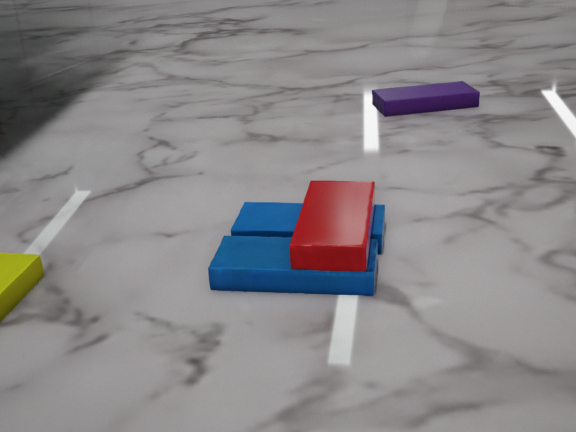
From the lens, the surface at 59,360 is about 7.0 in away.
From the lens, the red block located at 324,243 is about 7.7 in away.
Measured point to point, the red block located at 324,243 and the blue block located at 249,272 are 0.8 in apart.
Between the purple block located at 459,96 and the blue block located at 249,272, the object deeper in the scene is the purple block.
